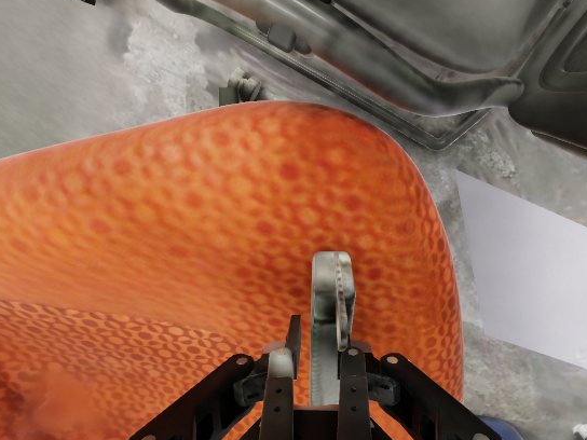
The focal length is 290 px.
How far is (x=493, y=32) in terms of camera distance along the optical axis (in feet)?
0.53

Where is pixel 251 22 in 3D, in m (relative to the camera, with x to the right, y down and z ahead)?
(-0.075, -0.381, 0.579)

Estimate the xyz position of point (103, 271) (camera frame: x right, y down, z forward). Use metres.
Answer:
(-0.126, 0.035, 0.209)

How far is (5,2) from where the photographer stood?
2.080 ft

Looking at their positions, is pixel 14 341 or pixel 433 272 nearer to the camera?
pixel 433 272

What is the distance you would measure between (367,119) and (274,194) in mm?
515

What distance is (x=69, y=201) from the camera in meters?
0.18

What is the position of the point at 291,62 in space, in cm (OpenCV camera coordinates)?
(0.2, -30.6, 57.2)

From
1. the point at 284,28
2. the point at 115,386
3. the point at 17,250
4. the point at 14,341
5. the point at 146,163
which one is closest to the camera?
the point at 284,28

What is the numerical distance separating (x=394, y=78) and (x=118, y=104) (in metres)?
0.70

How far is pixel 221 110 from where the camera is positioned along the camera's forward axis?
0.19m

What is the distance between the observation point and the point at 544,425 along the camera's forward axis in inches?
36.37

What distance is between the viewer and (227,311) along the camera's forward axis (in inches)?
9.20

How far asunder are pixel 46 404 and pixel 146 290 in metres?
0.23

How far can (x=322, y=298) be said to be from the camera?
15.5 centimetres

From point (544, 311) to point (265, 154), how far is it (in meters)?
0.97

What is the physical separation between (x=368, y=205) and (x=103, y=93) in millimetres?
722

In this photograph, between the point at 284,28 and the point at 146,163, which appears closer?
the point at 284,28

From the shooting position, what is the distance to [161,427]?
0.11 metres

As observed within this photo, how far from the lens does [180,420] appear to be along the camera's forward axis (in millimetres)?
113

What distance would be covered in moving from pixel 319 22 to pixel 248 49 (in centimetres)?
53.1

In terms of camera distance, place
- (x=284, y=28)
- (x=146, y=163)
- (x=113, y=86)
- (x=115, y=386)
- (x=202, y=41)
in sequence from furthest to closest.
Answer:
(x=113, y=86) → (x=202, y=41) → (x=115, y=386) → (x=146, y=163) → (x=284, y=28)

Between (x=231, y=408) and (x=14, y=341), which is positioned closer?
(x=231, y=408)
